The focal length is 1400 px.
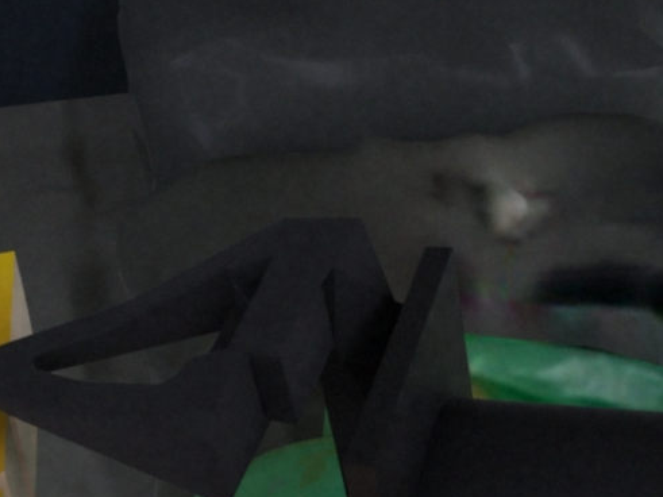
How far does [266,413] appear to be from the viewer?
27.2cm

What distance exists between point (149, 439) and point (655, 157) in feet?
4.296

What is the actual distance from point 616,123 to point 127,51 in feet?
1.937

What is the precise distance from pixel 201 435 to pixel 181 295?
2.12 inches

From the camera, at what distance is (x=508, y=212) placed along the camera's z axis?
1.437 meters

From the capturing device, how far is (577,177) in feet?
4.866

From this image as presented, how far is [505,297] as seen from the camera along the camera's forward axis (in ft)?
4.313

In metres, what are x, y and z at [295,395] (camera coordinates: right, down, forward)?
(-0.007, 0.028, 0.270)

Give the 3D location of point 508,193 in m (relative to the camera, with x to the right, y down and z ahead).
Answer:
(0.181, -0.055, 1.461)

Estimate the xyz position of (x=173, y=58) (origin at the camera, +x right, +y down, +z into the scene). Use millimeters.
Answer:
(-174, -208, 1540)

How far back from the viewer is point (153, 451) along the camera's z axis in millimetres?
262

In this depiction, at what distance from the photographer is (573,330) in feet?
4.245

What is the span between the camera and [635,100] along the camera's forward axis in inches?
62.43

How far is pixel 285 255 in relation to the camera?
0.285 meters

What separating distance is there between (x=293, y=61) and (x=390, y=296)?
124.5 centimetres

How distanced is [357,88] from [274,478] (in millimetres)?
665

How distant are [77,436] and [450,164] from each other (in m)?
1.256

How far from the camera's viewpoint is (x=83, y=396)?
27.9 cm
